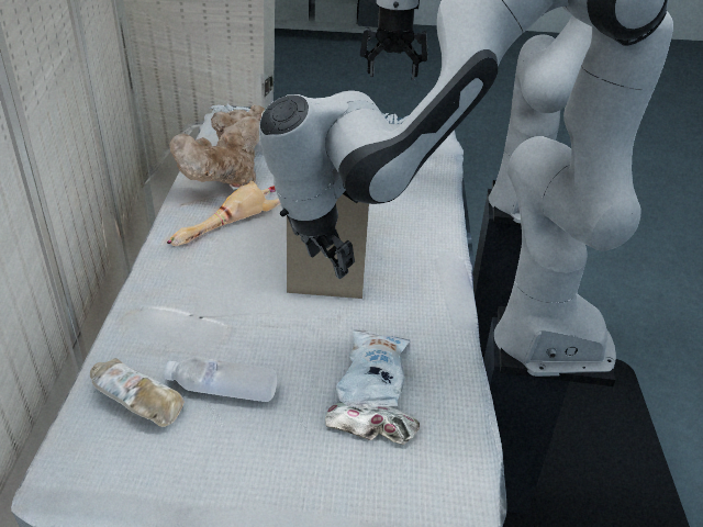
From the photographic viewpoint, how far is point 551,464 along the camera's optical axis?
184.3 cm

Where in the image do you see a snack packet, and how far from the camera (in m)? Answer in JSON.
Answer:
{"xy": [386, 382], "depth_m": 1.233}

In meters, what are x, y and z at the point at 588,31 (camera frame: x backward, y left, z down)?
(-1.446, -0.479, -0.470)

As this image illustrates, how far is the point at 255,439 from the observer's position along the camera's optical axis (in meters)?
1.17

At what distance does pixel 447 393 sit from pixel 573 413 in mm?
872

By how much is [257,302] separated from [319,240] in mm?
352

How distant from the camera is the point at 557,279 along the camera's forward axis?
1204 millimetres

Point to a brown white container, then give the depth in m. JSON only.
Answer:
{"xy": [146, 401], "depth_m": 1.157}

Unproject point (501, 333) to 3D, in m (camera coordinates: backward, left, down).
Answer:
(-1.339, -0.281, 0.131)

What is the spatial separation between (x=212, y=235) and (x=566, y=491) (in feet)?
3.51

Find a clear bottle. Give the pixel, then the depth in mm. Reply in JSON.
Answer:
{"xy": [249, 381], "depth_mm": 1200}

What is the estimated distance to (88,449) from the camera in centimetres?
113.7

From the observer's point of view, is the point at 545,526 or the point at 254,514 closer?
the point at 254,514

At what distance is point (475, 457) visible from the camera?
115.3cm

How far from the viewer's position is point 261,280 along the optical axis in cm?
149.4

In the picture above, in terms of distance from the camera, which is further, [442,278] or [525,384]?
[442,278]

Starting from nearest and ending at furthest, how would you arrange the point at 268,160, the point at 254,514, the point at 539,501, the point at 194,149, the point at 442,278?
the point at 268,160 → the point at 254,514 → the point at 442,278 → the point at 194,149 → the point at 539,501

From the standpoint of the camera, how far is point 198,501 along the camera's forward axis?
1.07 metres

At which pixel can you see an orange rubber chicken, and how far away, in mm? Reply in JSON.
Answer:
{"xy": [233, 210], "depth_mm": 1638}

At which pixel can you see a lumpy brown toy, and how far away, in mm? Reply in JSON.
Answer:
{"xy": [210, 167], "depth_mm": 1643}

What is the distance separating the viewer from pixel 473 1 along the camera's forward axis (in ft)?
3.00

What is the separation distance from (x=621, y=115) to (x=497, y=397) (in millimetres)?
589
